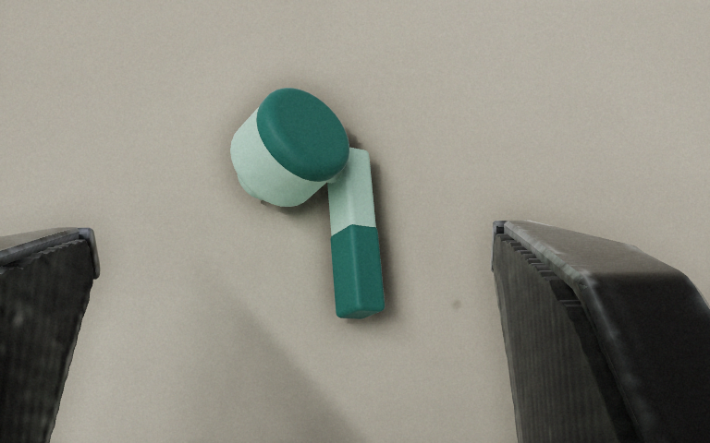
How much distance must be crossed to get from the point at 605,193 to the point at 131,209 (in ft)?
0.23

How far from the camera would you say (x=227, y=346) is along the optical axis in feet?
0.34

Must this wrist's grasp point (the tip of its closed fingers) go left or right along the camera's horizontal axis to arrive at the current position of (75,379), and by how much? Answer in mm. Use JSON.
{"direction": "left", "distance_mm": 30}

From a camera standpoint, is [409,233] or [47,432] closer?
[47,432]

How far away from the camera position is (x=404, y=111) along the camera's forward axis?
0.11m

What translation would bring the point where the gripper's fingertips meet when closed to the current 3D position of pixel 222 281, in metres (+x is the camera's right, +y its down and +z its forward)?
(-0.011, 0.006, 0.027)

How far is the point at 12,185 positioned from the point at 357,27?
57mm

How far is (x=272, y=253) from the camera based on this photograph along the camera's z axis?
0.354 ft

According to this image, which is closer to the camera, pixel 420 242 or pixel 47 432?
pixel 47 432

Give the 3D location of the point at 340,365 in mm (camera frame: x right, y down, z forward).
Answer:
(-2, 20, 103)

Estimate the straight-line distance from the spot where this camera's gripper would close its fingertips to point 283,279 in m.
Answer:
0.03

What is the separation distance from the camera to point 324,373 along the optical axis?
0.337 feet

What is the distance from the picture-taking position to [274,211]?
0.11 m

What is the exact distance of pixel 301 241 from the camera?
0.355 feet

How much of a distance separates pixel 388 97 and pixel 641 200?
0.131ft

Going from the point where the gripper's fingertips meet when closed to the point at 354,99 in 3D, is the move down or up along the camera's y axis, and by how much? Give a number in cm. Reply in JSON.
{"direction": "up", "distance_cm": 2.1}

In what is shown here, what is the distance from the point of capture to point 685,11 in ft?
0.39

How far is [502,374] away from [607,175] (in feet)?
0.11

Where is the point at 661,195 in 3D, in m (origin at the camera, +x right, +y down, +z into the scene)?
(0.044, -0.004, 0.110)

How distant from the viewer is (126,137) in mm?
114

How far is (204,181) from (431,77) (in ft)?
0.12

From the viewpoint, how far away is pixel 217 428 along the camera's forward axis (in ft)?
0.33

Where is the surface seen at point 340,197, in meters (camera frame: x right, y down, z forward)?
(-0.002, -0.003, 0.105)
